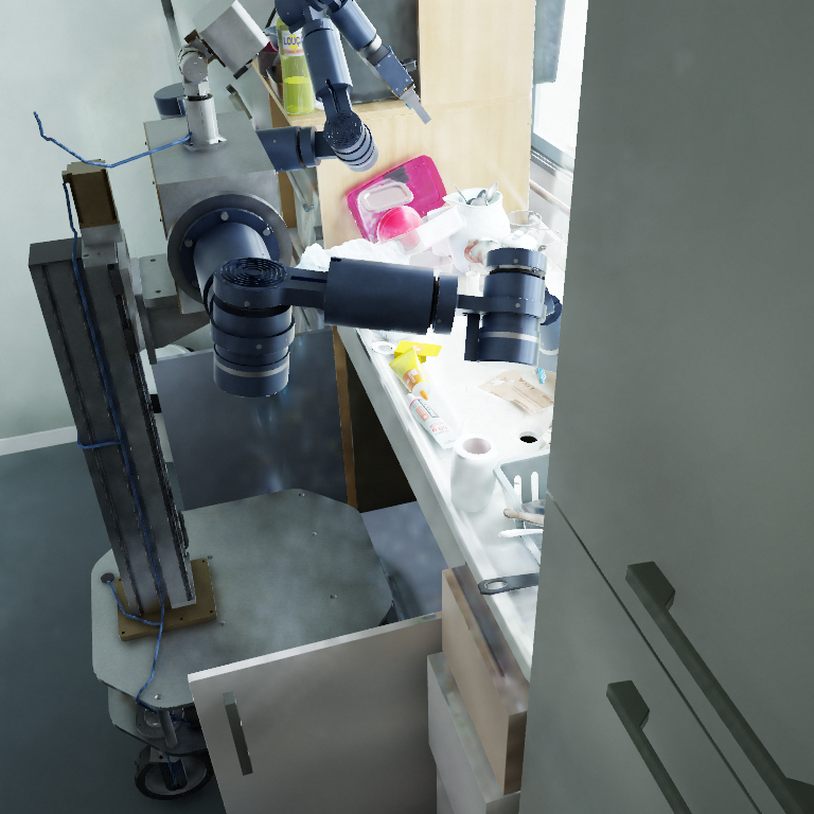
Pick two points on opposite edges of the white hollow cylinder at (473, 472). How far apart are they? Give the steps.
Real size ≈ 11.8 cm
Edges: (469, 511), (478, 433)
Apparent size = √((478 - 469)² + (511 - 433)²) = 79 px
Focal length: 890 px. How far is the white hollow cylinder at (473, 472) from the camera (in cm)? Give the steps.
Distance = focal length · real size / apparent size = 890 · 11.8 / 79 = 132.9 cm
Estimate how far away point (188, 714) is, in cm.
174.4
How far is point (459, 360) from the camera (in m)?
1.84
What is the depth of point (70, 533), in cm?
260.0
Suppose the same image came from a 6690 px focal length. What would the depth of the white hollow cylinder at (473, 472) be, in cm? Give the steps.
Distance = focal length · real size / apparent size = 6690 · 11.8 / 79 = 999.3 cm
